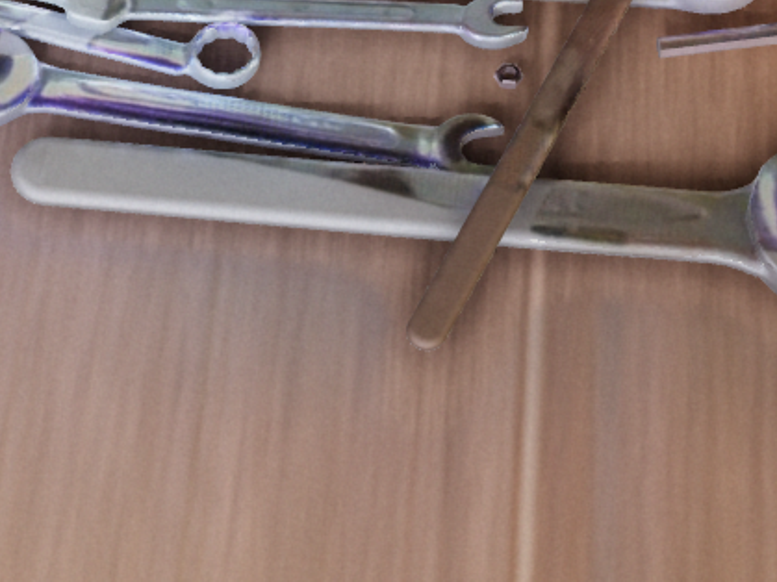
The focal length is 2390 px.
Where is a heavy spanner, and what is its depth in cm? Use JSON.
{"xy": [303, 193], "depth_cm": 58.5}
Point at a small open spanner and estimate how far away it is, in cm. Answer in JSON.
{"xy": [123, 4], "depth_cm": 61.5}
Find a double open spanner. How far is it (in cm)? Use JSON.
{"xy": [271, 126], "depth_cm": 59.9}
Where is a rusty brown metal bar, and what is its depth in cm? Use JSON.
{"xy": [534, 134], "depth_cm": 58.6}
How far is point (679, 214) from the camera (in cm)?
57.8
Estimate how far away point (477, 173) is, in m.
0.59
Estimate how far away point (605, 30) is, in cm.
59.9
